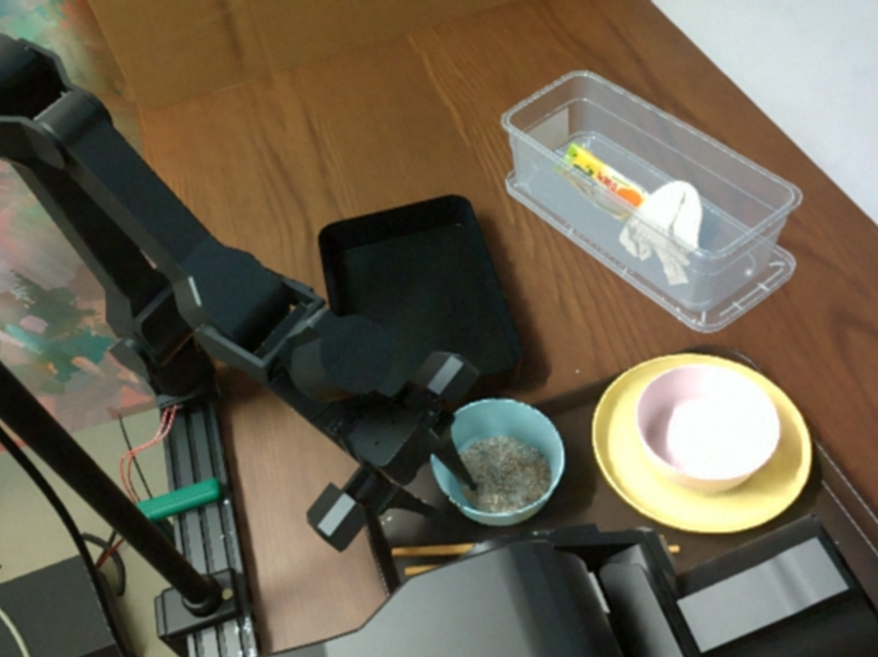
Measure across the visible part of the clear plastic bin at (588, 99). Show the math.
Real size ≈ 33.3 cm
Edge pixels: (505, 112), (769, 263)
Size in the image = √((769 - 505)² + (263 - 112)²) = 304 px
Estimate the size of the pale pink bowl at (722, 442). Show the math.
Real size ≈ 12.0 cm
Edge pixels: (656, 377), (752, 473)
Size in the image = √((752 - 656)² + (473 - 377)²) = 136 px
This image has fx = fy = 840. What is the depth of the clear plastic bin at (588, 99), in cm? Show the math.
Depth = focal length × real size / size in the image = 840 × 33.3 / 304 = 92.0 cm
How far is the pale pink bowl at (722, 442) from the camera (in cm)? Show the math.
Depth = focal length × real size / size in the image = 840 × 12.0 / 136 = 74.1 cm
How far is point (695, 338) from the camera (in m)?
0.86
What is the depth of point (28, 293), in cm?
157.3
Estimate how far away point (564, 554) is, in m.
0.28
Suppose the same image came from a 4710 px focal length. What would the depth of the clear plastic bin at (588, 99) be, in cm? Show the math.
Depth = focal length × real size / size in the image = 4710 × 33.3 / 304 = 515.9 cm
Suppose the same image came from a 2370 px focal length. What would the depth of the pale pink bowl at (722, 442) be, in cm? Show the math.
Depth = focal length × real size / size in the image = 2370 × 12.0 / 136 = 209.1 cm
